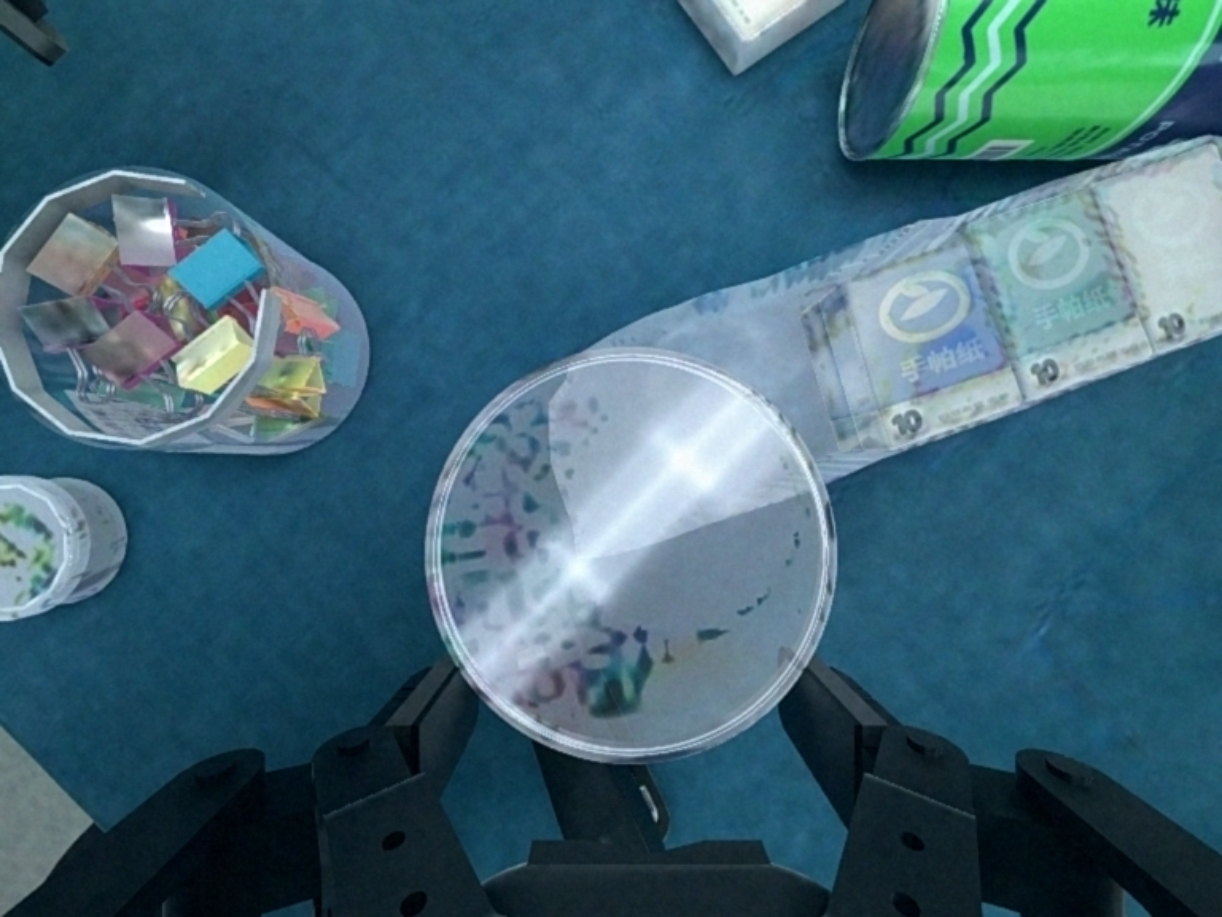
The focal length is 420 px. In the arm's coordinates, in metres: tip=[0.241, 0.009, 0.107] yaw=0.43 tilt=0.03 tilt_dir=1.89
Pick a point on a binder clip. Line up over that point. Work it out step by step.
Binder clip: pixel (225, 261)
Spot straight below the gripper: (620, 592)
Offset right in the image ≈ -0.140 m
Offset up in the image ≈ 0.133 m
Image right, in the arm's axes = (cos(yaw), sin(yaw)) = (cos(0.43), sin(0.43)) = (0.909, 0.417)
Image up, in the arm's axes = (-sin(yaw), cos(yaw)) = (-0.417, 0.909)
Move = offset right · image right + offset up · image up = -0.140 · (0.909, 0.417) + 0.133 · (-0.417, 0.909) = (-0.183, 0.063) m
New position = tip + move = (0.241, 0.009) + (-0.183, 0.063) = (0.058, 0.072) m
Length of the move = √((-0.183)² + 0.063²) = 0.194 m
Already lined up (within 0.02 m)? 0.194 ≥ 0.02, so no
